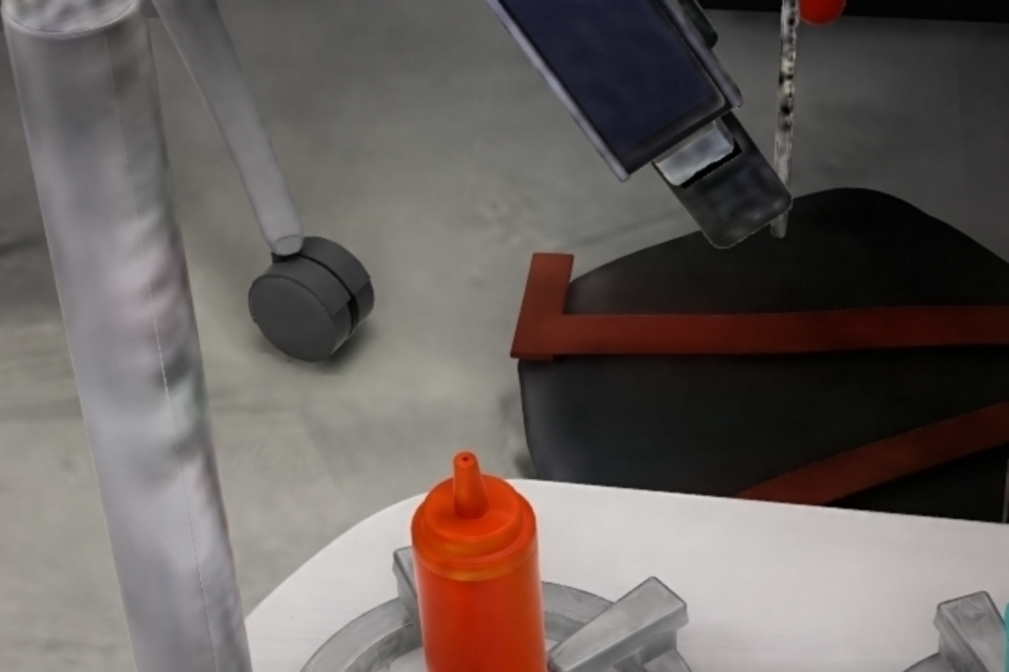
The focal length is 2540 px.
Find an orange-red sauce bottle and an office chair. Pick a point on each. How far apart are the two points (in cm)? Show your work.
Orange-red sauce bottle: pixel (477, 516), depth ≈ 70.1 cm
Office chair: pixel (303, 277), depth ≈ 158.6 cm
Offset across the image ≈ 13.4 cm
Depth offset = 158.6 − 70.1 = 88.5 cm
Straight-line distance = √(offset across the image² + depth offset²) = √(13.4² + 88.5²) = 89.5 cm
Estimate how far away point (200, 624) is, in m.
0.530
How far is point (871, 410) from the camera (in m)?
1.444
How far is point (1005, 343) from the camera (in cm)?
147.9
